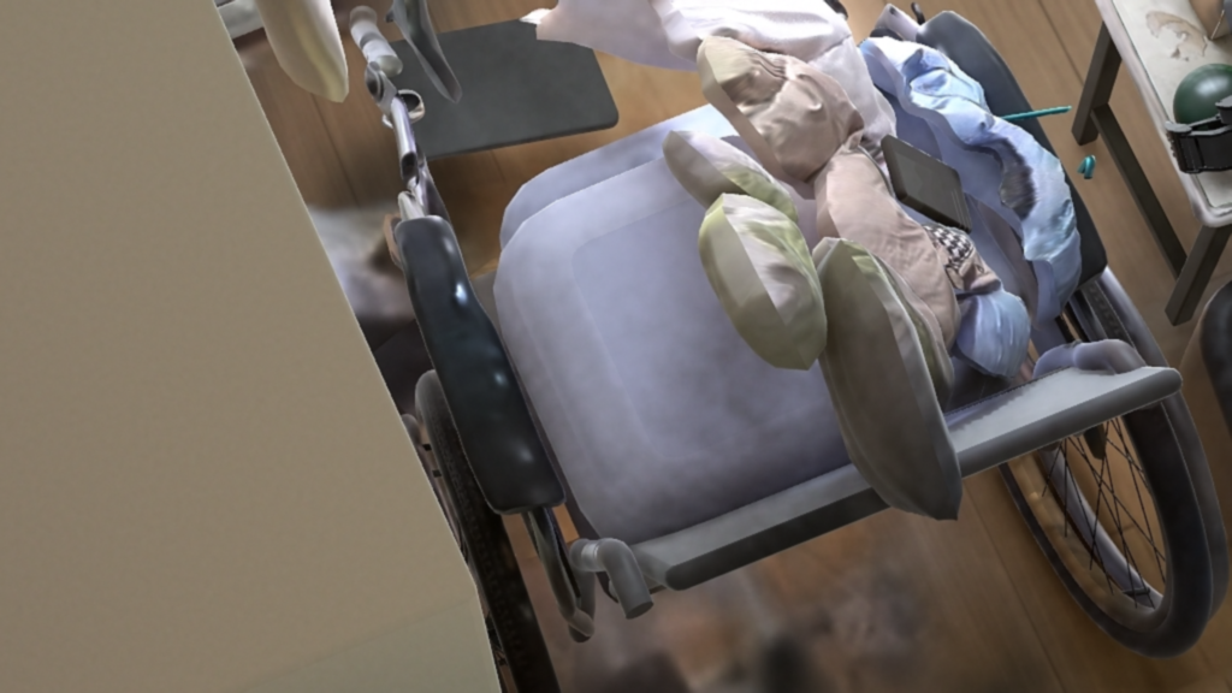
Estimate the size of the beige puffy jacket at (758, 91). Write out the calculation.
Actual size ≈ 13.5 cm
Opposite edges: (700, 45), (837, 155)
Size in the image = √((837 - 700)² + (155 - 45)²) = 176 px
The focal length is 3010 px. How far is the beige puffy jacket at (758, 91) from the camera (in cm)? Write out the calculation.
Depth = focal length × actual size / size in the image = 3010 × 13.5 / 176 = 230.9 cm
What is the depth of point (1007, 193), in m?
2.386
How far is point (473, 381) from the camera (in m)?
2.394
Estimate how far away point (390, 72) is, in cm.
276.7
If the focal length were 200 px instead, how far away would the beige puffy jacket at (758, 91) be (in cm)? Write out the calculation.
Depth = focal length × actual size / size in the image = 200 × 13.5 / 176 = 15.3 cm
